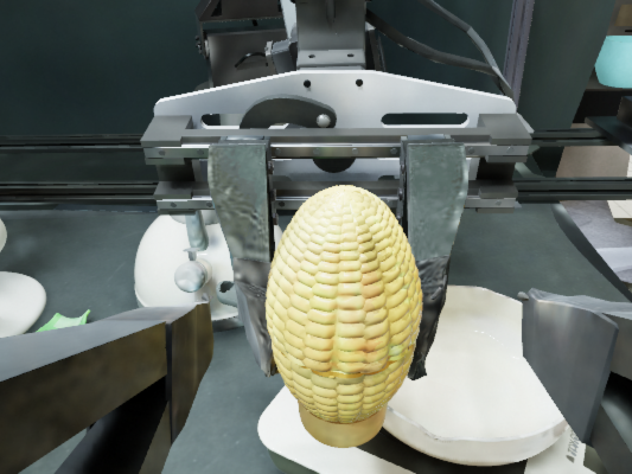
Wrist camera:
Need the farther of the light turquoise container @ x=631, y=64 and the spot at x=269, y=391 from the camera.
light turquoise container @ x=631, y=64
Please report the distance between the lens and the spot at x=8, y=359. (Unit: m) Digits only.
0.058
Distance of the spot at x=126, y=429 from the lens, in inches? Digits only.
3.5
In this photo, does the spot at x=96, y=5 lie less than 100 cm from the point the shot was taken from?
yes
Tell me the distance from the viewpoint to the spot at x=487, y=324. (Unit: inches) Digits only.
12.7
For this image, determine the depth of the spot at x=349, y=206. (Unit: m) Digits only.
0.113
